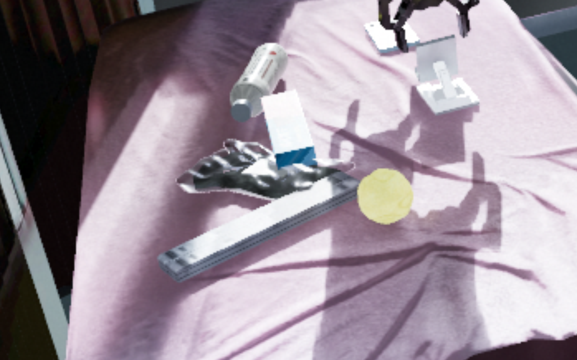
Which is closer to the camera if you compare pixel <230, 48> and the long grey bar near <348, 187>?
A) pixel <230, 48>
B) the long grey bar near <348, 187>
B

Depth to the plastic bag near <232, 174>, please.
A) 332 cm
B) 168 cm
B

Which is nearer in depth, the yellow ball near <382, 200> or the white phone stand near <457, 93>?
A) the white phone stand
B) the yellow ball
B

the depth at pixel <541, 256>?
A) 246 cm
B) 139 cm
B

